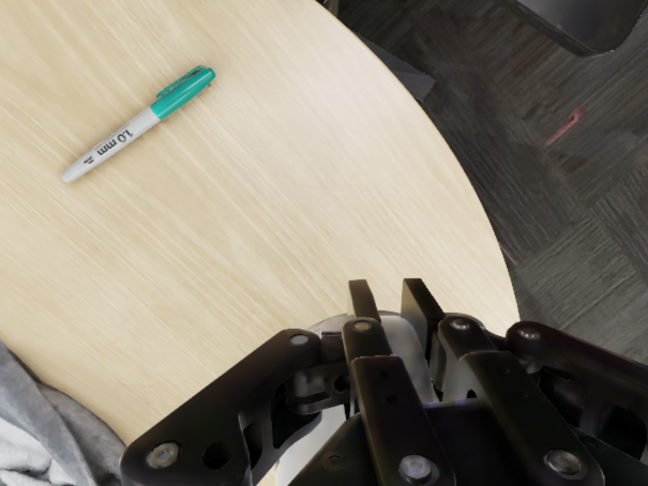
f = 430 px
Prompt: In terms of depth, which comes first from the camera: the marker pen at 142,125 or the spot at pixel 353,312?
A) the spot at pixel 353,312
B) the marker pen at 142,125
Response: A)

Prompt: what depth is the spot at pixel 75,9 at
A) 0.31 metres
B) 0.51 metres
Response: A)

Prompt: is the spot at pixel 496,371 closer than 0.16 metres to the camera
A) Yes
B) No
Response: A)

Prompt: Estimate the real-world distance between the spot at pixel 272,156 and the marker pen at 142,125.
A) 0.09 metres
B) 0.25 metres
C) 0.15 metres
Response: A)

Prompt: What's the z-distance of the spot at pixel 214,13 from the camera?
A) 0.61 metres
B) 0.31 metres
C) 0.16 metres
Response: B)

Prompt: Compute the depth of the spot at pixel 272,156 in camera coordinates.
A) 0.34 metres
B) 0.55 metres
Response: A)

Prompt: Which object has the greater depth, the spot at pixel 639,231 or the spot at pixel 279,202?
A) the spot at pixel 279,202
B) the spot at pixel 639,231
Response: B)

